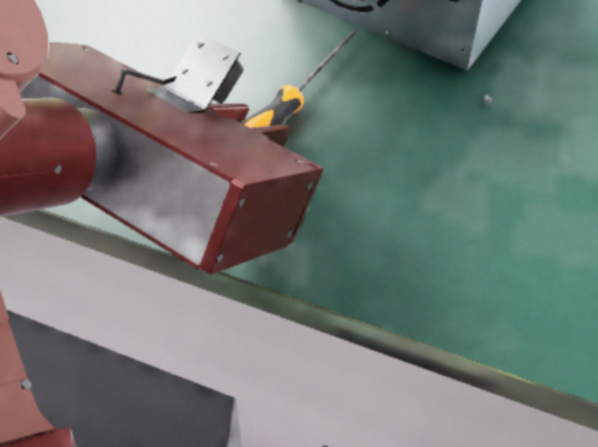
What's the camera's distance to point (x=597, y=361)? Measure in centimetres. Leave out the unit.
45.5
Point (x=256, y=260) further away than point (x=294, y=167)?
yes
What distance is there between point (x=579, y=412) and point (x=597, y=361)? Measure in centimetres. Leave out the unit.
2.8
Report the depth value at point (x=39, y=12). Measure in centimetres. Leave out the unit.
24.0
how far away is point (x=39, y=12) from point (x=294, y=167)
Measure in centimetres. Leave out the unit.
18.2
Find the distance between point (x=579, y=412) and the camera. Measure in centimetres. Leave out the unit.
45.1
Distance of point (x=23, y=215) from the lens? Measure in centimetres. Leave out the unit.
52.4
